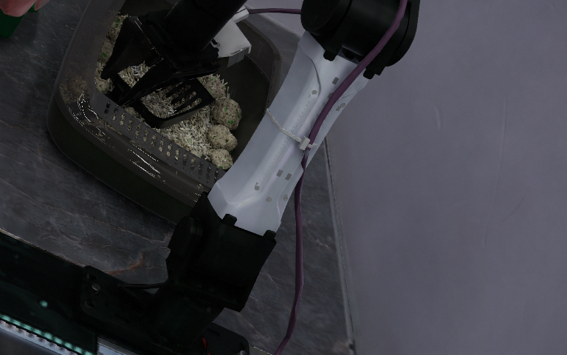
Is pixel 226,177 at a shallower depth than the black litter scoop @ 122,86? yep
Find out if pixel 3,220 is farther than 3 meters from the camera nope
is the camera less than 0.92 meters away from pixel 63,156 nope
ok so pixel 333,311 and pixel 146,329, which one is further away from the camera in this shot pixel 333,311
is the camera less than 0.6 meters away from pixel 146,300 nope
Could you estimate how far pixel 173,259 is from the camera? 1.39 meters
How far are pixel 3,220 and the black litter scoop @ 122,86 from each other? 0.28 meters
